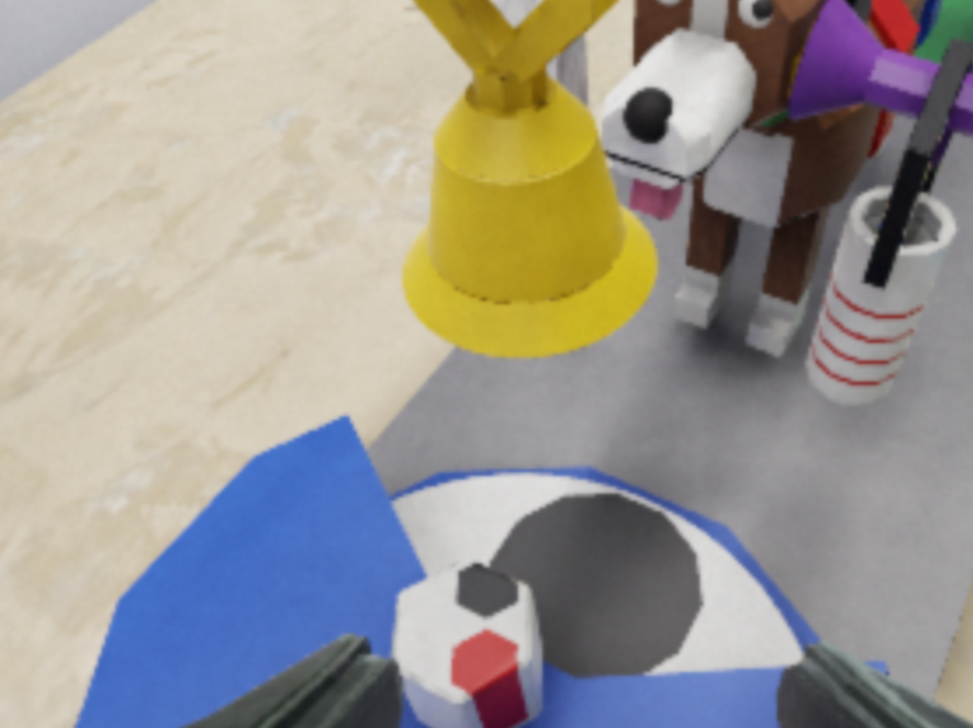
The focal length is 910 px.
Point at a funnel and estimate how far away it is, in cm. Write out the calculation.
Position in the image: (845, 78)
Edge pixels: (805, 51), (923, 101)
Size in pixels = √((923 - 805)² + (101 - 51)²) = 128 px
Real size ≈ 2.4 cm
Distance from the camera = focal length · real size / size in pixels = 910 · 2.4 / 128 = 17.1 cm
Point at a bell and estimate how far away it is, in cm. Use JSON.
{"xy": [523, 159], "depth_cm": 11.6}
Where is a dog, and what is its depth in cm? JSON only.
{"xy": [747, 43], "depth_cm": 17.4}
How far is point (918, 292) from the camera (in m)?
0.202
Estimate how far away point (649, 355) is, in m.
0.305
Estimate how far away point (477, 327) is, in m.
0.129
